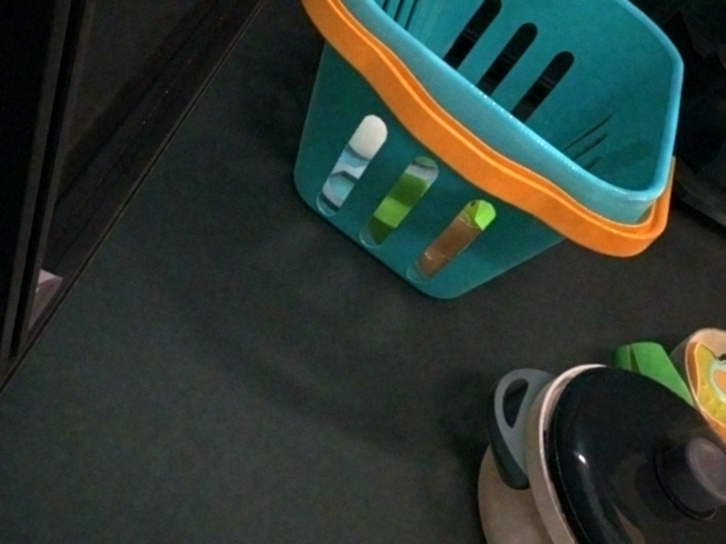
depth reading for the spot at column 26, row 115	5.1 inches
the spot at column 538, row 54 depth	17.7 inches
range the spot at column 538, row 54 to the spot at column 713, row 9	17.3 inches
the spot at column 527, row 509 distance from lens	10.3 inches
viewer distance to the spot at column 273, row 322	12.1 inches
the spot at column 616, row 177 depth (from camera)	12.8 inches
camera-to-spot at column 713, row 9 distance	29.6 inches
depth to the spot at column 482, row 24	24.8 inches
